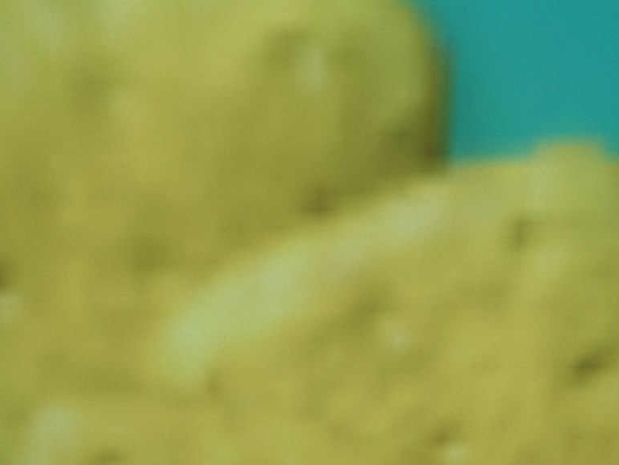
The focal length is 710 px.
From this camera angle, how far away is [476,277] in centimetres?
5.4

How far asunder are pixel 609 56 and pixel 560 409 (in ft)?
0.093

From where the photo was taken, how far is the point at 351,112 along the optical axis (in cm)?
4.9

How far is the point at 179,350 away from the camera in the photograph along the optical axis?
5.6cm

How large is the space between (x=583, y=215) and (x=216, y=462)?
36 millimetres

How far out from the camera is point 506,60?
0.048 m

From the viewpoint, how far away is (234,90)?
4.9 cm

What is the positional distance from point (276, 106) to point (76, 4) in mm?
15

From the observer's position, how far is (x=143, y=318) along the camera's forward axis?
5.5 centimetres

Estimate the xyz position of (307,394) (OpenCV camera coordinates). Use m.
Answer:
(0.000, 0.013, 0.058)

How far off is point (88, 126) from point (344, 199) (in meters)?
0.019

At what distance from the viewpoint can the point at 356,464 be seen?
0.198ft

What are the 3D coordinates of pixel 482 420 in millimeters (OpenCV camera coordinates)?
(14, 16, 59)

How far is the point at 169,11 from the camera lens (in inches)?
1.85

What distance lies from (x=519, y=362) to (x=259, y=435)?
0.022 m

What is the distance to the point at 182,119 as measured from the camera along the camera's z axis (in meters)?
0.050

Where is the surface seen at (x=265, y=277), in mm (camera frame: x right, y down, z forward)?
(-3, 3, 54)
